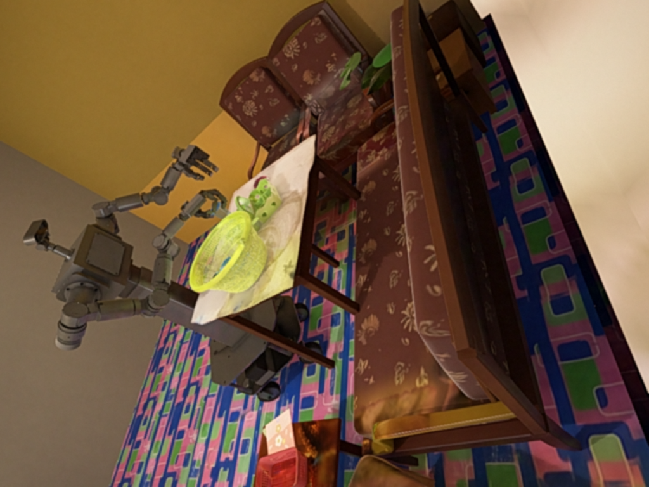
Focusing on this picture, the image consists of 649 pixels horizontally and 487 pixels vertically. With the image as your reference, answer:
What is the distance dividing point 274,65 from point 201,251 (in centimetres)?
172.1

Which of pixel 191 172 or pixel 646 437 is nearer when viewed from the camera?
pixel 646 437

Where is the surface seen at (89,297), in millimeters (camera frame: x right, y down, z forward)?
(-935, 213, 1633)

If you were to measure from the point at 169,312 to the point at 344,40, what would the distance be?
198.6 centimetres

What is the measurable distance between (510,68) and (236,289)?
2043mm

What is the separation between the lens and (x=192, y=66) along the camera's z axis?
3.113 metres

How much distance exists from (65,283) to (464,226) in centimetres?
155.6

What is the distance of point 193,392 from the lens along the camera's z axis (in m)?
3.150

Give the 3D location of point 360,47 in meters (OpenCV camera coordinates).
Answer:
(0.240, -1.292, 2.710)

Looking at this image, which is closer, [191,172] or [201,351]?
[191,172]

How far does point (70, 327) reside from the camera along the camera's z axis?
148.5 centimetres

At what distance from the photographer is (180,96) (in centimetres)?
332.2

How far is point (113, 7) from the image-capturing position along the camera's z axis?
2.807 m

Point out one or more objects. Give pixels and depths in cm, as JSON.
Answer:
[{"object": "green plastic caddy", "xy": [269, 194], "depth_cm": 187.8}, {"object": "green plastic basket", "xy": [231, 217], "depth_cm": 168.8}, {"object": "red plastic basket", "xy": [295, 477], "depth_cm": 154.3}]

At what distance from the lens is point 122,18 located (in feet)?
9.395

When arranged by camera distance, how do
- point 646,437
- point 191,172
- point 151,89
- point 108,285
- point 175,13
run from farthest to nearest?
point 151,89 → point 175,13 → point 191,172 → point 108,285 → point 646,437

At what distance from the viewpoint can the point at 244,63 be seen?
3.072 metres

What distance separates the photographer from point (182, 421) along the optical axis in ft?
10.036
